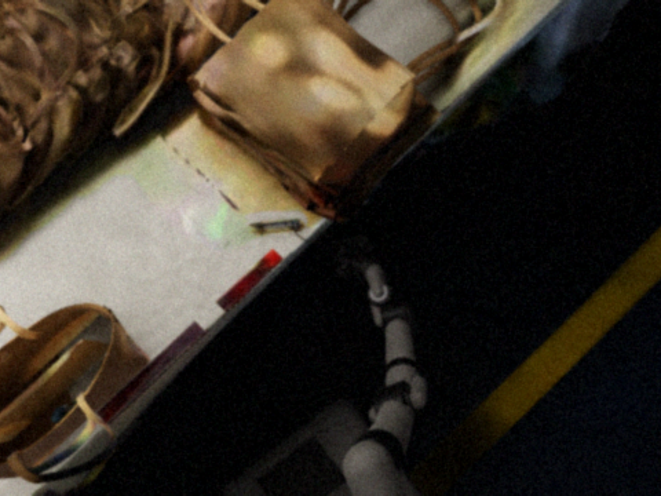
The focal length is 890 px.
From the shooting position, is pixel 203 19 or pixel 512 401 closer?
pixel 203 19

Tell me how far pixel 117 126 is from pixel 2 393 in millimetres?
598

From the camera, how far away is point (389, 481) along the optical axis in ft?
4.700

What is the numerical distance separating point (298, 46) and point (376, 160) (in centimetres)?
28.9

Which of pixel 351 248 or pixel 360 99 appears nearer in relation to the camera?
pixel 360 99

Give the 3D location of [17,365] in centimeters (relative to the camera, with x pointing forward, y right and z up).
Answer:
(171.9, -60.5, -22.8)

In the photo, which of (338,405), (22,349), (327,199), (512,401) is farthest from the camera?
(512,401)

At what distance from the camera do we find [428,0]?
196.9 cm

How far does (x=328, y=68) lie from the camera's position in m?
1.699

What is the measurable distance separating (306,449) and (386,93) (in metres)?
1.175

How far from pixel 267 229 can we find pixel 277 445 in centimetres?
91.2

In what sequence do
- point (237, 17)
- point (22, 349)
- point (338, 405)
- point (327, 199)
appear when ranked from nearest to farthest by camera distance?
point (22, 349) < point (327, 199) < point (237, 17) < point (338, 405)

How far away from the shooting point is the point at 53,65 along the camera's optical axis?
1.828 m

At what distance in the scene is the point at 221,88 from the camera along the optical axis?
1733mm

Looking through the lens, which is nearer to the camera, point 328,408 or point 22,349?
point 22,349

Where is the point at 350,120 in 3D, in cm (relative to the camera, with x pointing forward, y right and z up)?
(169.0, 3.8, 24.1)

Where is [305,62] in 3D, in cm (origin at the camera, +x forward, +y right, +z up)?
(170.9, -4.9, 35.5)

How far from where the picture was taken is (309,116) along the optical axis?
171.5cm

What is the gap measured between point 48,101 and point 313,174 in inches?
21.57

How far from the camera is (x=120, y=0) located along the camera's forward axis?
1.827 m

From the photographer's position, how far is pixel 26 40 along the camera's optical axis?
1.801m

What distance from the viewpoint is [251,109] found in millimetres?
1726

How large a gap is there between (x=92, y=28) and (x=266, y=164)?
0.446 meters
